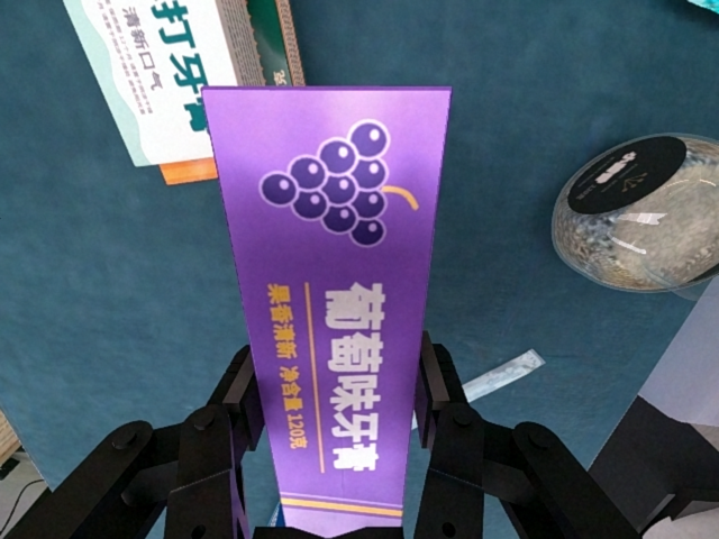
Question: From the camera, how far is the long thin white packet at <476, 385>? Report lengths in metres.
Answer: 0.321 m.

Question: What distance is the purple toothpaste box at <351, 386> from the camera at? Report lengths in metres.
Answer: 0.107 m.

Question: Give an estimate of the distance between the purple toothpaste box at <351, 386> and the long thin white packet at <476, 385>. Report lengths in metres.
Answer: 0.258 m.

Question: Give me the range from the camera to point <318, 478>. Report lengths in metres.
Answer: 0.128 m.

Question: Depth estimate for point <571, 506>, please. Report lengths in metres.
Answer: 0.068 m.

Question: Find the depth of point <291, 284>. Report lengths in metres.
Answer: 0.089 m.

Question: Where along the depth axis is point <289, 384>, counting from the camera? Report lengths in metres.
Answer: 0.105 m.

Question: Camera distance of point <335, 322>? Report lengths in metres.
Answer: 0.095 m.

